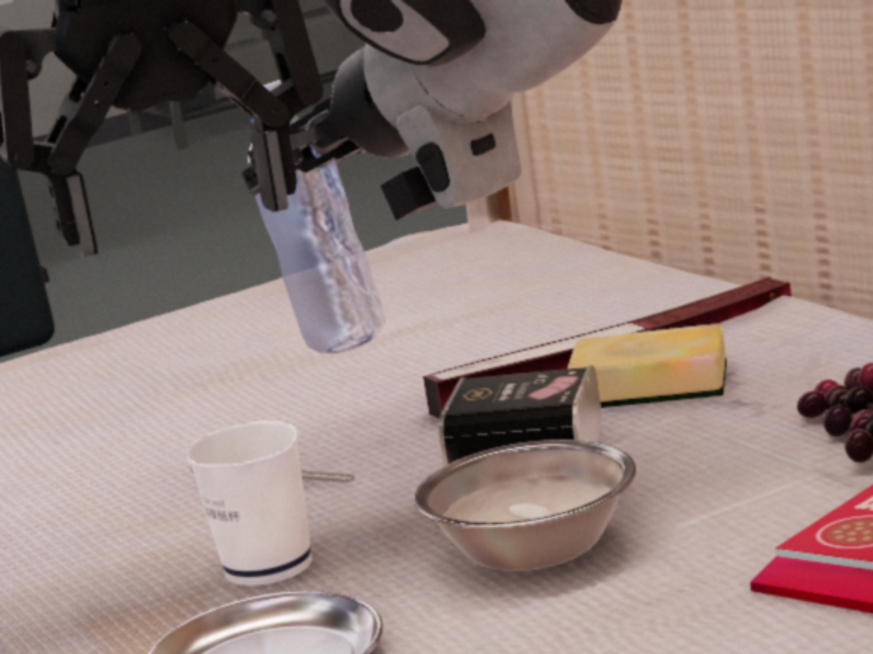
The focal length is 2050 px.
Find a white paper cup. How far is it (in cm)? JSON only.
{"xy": [240, 508], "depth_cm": 126.3}
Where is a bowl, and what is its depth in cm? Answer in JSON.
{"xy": [517, 541], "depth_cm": 120.0}
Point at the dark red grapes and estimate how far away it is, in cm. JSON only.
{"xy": [854, 401], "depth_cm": 131.9}
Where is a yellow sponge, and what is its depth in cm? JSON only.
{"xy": [638, 364], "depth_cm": 144.7}
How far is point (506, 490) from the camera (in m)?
1.295
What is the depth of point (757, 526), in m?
1.228
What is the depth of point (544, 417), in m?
1.343
